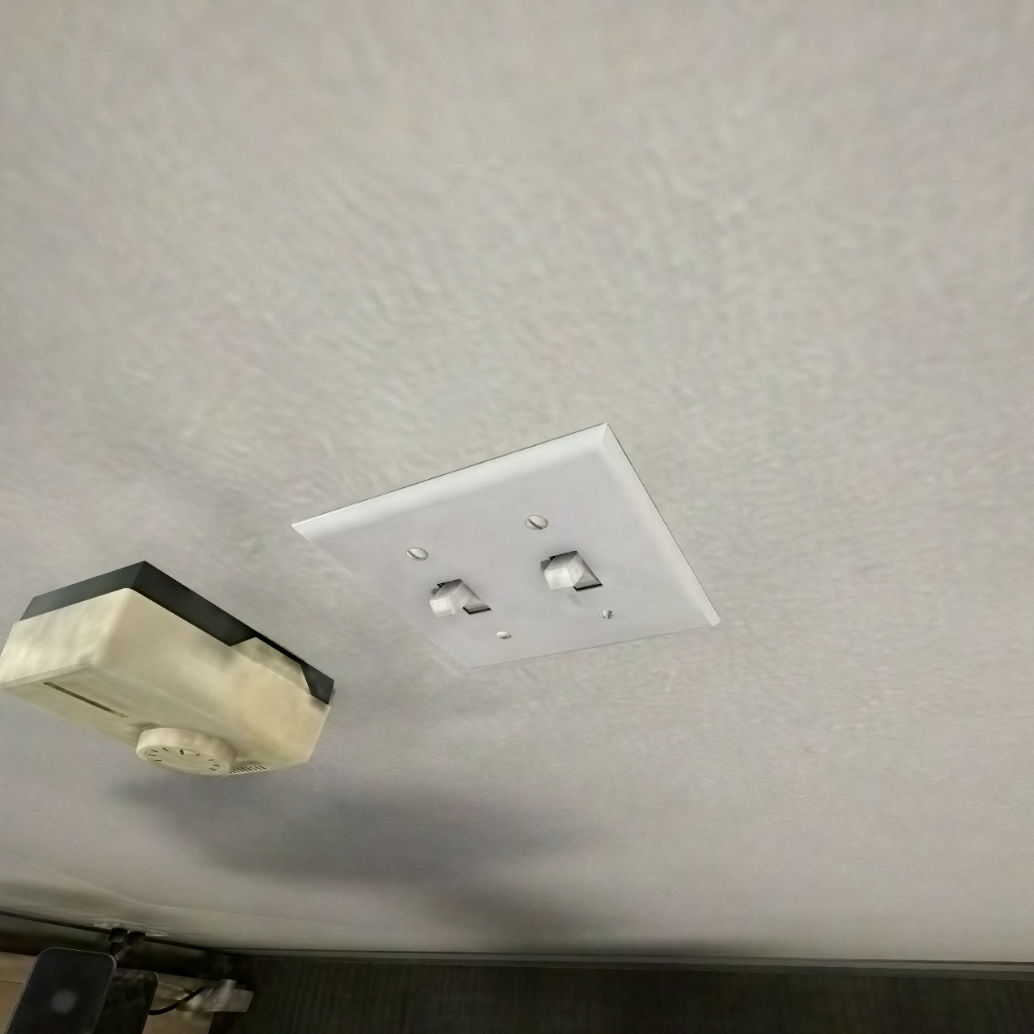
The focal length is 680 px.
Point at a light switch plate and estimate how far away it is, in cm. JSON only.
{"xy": [500, 548], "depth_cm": 22.8}
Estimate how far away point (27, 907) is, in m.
1.159
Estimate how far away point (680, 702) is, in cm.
32.5
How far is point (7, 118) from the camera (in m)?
0.134
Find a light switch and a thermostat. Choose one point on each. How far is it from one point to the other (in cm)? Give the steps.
Light switch: at (460, 592), depth ≈ 24.3 cm
Thermostat: at (155, 672), depth ≈ 25.1 cm
Offset in the image plane ≈ 11.7 cm
Depth offset = 25.1 - 24.3 = 0.8 cm
Straight-line distance = √(offset in the image plane² + depth offset²) = √(11.7² + 0.8²) = 11.7 cm
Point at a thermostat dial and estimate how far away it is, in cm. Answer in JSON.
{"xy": [188, 760], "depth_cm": 29.1}
